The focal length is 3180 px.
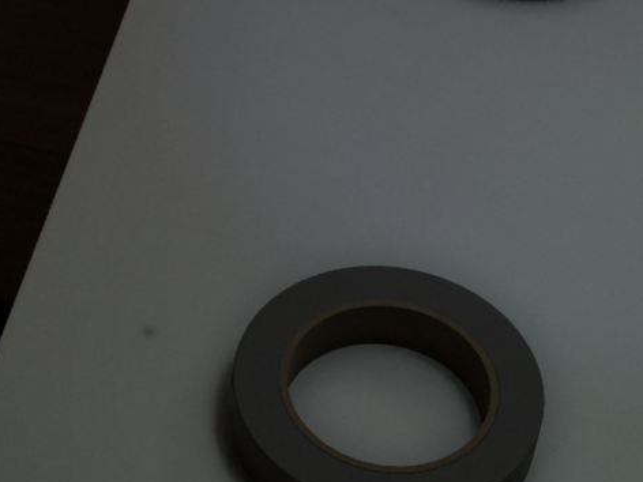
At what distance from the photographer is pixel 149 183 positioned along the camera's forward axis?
1033mm

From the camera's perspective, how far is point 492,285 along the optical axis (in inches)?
40.12

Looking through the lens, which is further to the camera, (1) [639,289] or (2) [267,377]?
(1) [639,289]

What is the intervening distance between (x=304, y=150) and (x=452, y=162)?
0.162 feet

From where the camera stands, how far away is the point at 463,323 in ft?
3.223

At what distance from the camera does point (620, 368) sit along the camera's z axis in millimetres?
1002

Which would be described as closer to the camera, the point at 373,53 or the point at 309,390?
the point at 309,390

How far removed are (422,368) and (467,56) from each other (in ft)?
0.457

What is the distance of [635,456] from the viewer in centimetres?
97.9

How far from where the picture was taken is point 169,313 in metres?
0.997

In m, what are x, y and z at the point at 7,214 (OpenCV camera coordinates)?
(-0.197, -0.017, 2.000)

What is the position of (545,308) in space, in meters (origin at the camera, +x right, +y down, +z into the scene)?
(0.071, 0.022, 1.015)

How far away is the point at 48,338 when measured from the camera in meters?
0.986

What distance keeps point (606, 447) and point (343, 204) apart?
12.3 centimetres

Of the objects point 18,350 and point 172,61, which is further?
point 172,61

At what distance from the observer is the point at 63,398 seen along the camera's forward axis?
3.186 feet

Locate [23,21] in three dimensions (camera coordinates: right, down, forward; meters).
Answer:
(-0.197, -0.146, 2.113)

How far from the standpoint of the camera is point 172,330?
993 millimetres

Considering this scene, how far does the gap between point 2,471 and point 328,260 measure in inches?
5.30

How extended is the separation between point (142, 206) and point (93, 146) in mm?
30

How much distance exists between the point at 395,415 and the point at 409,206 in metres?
0.087
